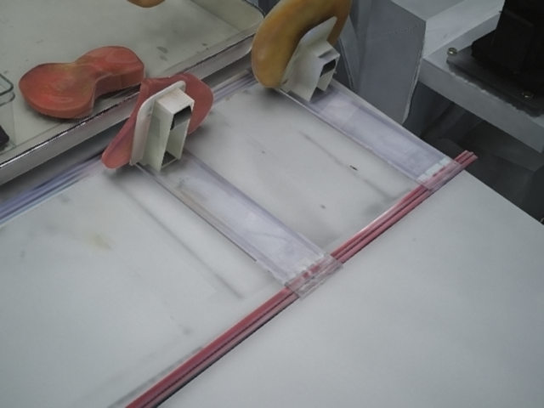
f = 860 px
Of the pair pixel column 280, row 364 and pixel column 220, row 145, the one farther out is pixel column 220, row 145.
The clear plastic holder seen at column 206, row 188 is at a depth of 57cm.
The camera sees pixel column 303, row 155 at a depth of 61cm.
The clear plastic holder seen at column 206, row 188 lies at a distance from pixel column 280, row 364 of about 14cm.
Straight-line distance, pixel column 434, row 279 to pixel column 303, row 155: 14cm.
